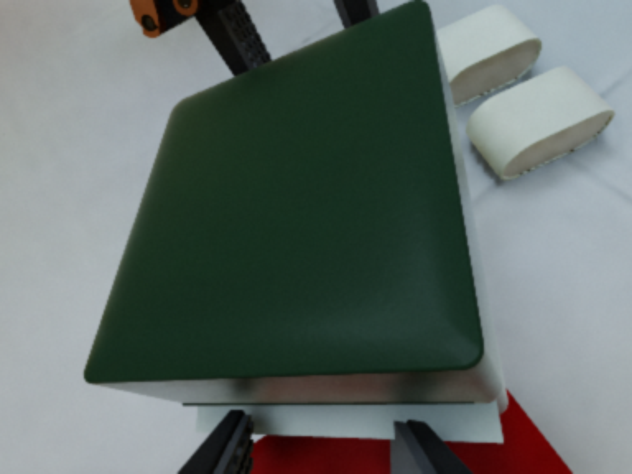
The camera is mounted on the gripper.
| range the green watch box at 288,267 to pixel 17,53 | 0.530 metres |
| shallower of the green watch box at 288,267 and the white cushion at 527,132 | the green watch box |
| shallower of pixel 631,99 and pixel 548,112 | pixel 548,112 |
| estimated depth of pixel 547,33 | 0.305 metres |
